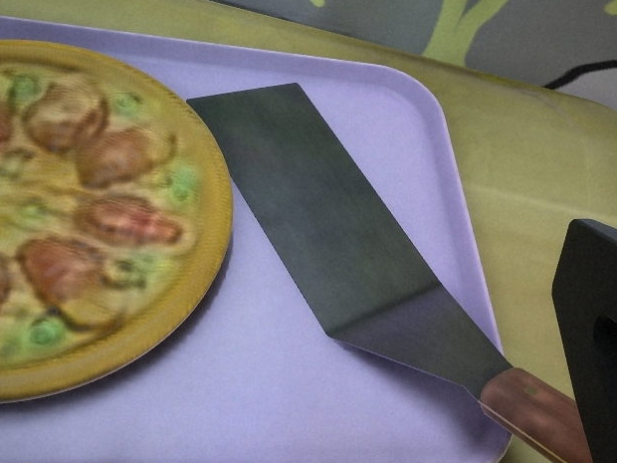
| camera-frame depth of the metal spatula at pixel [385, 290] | 28.8 centimeters |
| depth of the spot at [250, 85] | 34.3 centimeters |
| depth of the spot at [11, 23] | 31.9 centimeters |
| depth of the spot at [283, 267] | 28.4 centimeters |
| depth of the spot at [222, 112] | 32.6 centimeters |
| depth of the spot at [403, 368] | 26.9 centimeters |
